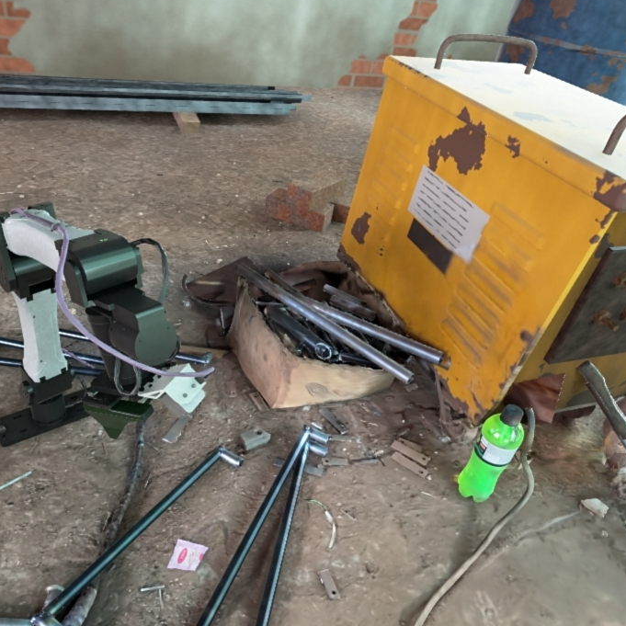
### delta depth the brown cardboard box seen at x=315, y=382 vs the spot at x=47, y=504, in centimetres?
24 cm

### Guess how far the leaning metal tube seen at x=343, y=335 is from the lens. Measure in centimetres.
116 cm

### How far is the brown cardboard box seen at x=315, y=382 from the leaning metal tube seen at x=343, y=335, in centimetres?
12 cm

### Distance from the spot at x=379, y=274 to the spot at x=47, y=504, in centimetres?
86 cm

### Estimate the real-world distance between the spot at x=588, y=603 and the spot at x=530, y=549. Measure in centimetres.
11 cm

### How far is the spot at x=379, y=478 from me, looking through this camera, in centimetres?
105 cm

